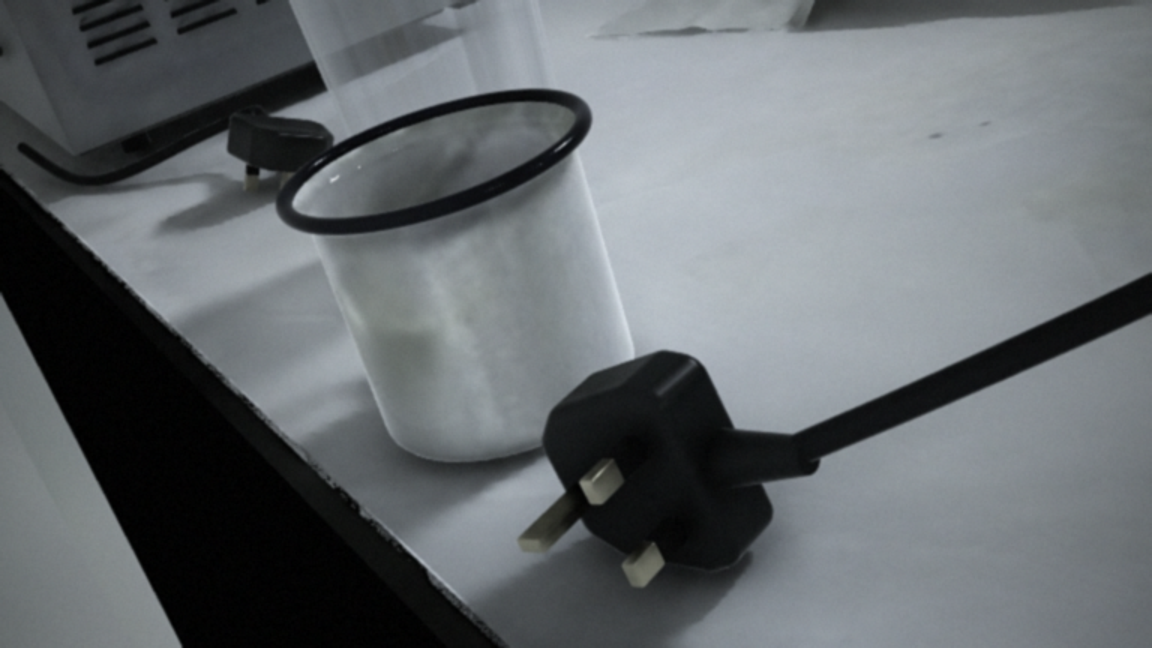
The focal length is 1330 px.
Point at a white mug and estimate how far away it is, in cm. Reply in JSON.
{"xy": [471, 192], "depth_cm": 33.6}
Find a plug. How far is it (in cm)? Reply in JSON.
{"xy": [269, 144], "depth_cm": 64.7}
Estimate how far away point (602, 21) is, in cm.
80.0
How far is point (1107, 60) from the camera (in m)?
0.525
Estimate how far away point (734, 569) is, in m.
0.307
